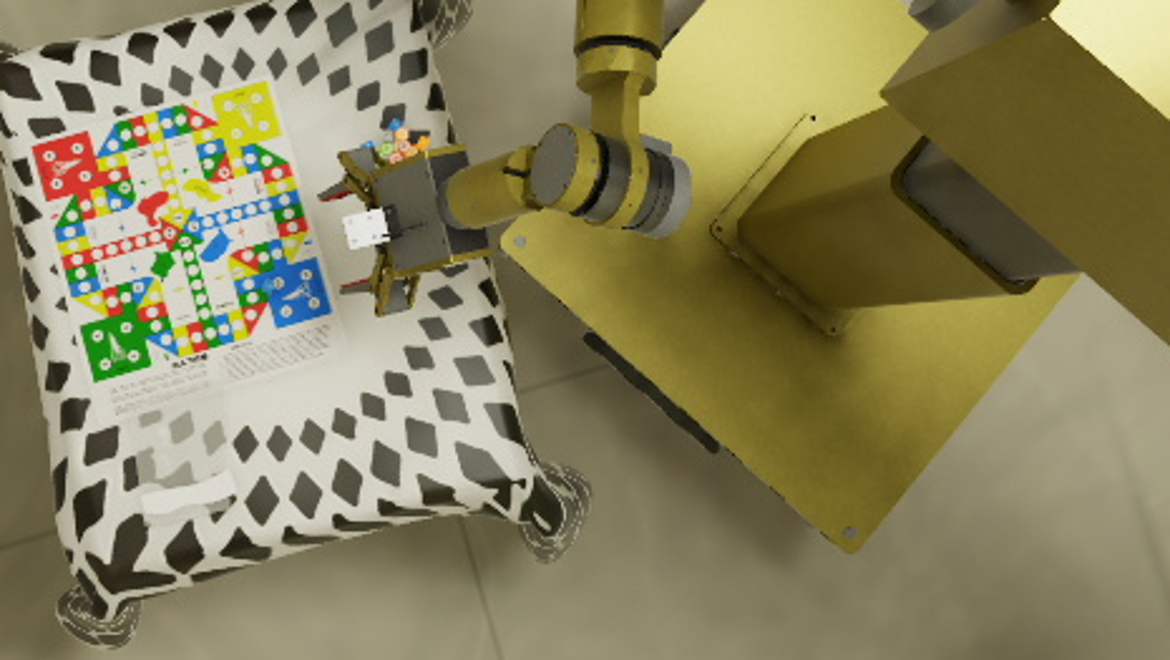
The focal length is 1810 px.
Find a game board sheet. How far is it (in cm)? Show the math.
Location: (179, 280)
Edges: (145, 108), (220, 374)
Apparent size = √((220 - 145)² + (374 - 108)²) = 276 px
Real size ≈ 25.7 cm
Depth = focal length × real size / apparent size = 1810 × 25.7 / 276 = 168.5 cm
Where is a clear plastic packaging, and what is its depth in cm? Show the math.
Location: (195, 439)
Edges: (174, 390), (193, 485)
Apparent size = √((193 - 174)² + (485 - 390)²) = 97 px
Real size ≈ 8.8 cm
Depth = focal length × real size / apparent size = 1810 × 8.8 / 97 = 164.2 cm
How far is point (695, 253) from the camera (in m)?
1.95
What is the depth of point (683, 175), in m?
1.31
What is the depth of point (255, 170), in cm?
170.2
